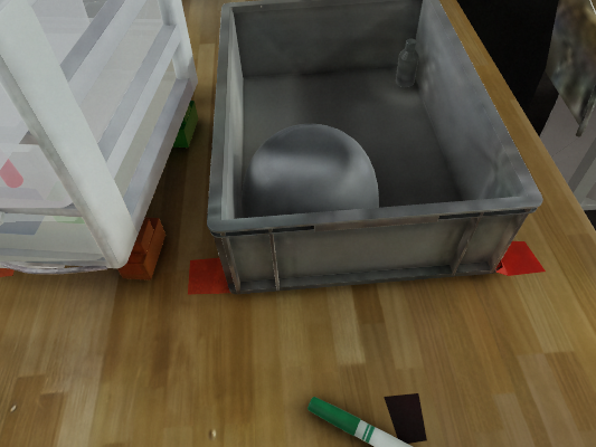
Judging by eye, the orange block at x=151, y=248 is 504 millimeters from the camera.
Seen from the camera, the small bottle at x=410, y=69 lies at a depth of 670 millimeters.
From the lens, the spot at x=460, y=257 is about 467 millimeters away.
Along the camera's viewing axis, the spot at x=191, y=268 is 516 millimeters out.
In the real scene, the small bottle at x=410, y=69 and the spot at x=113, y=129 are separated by 428 millimeters, point to point.
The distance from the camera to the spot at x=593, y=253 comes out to 516 millimeters.
